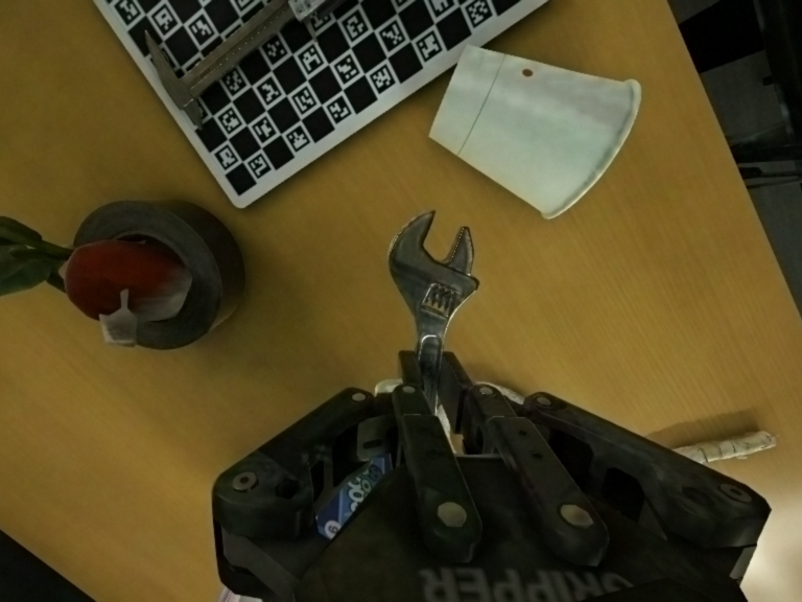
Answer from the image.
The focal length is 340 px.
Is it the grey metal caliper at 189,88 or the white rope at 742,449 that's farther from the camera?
white rope
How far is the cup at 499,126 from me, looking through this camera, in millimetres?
215
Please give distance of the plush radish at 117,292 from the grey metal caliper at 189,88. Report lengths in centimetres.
16.6
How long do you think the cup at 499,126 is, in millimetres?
109
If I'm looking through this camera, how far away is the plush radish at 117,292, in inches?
9.2
